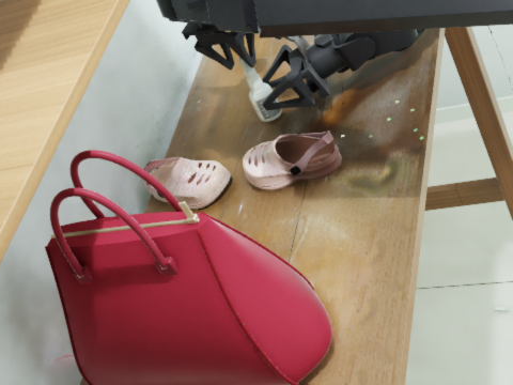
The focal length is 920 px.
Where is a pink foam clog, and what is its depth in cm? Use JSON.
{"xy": [279, 158], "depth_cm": 136.6}
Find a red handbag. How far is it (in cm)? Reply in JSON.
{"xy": [255, 330], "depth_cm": 107.4}
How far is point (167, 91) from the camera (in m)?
1.695
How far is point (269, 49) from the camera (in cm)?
168.0
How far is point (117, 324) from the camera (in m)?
1.127
